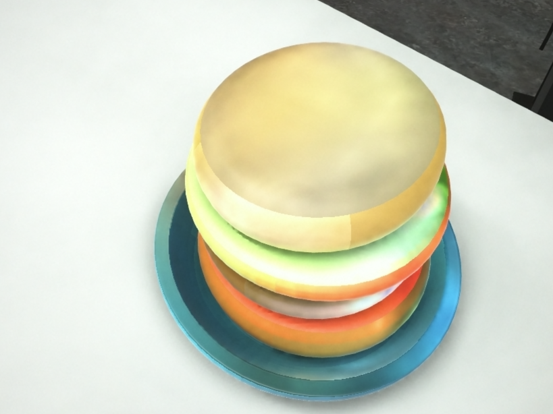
Can you tell how far pixel 448,195 is from the camera?
148 mm from the camera.
If I drew a straight line from pixel 189,267 to pixel 119,52, how long would it be?
About 124 mm apart.
Give me the depth of pixel 300,98.
Roughly 141 mm.
Is the camera more than 300 mm away from pixel 189,267? Return a boolean.
false
How far does pixel 167,148 lie from the point of view of this shot?
Somewhere near 223 mm.
